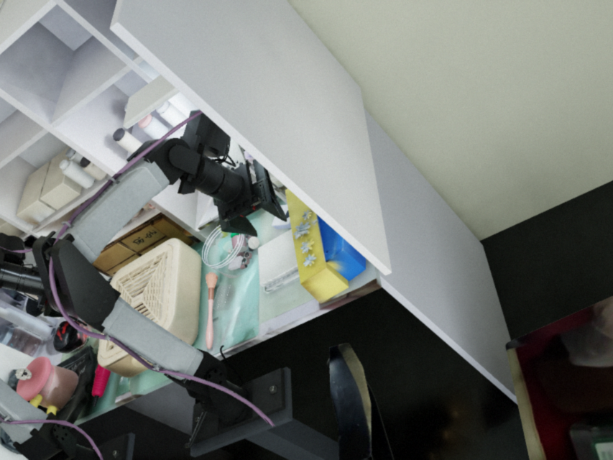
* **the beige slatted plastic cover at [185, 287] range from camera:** 142 cm
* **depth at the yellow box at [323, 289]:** 119 cm
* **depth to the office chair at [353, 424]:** 114 cm
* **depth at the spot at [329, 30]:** 144 cm
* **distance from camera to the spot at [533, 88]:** 159 cm
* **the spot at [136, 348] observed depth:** 101 cm
